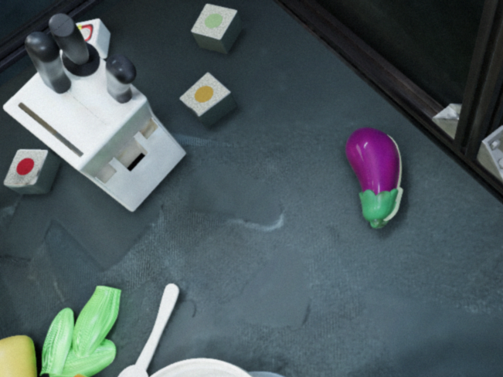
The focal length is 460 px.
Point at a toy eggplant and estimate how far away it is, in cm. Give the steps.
Pixel: (365, 151)
Endpoints: (365, 127), (391, 218)
Apparent size = √((391 - 365)² + (218 - 127)²) = 95 px
Actual size ≈ 7.4 cm
Distance = focal length × actual size / apparent size = 460 × 7.4 / 95 = 35.8 cm
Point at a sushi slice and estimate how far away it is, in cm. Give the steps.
Pixel: (43, 171)
Endpoints: (23, 193), (42, 149)
Apparent size = √((42 - 23)² + (193 - 149)²) = 48 px
Actual size ≈ 4.8 cm
Distance = focal length × actual size / apparent size = 460 × 4.8 / 48 = 46.0 cm
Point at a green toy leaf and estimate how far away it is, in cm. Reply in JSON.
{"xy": [107, 354], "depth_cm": 36.4}
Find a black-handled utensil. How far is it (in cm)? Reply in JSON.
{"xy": [78, 51], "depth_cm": 28.4}
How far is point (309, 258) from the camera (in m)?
0.363
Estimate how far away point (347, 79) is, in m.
0.420
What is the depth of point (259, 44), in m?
0.458
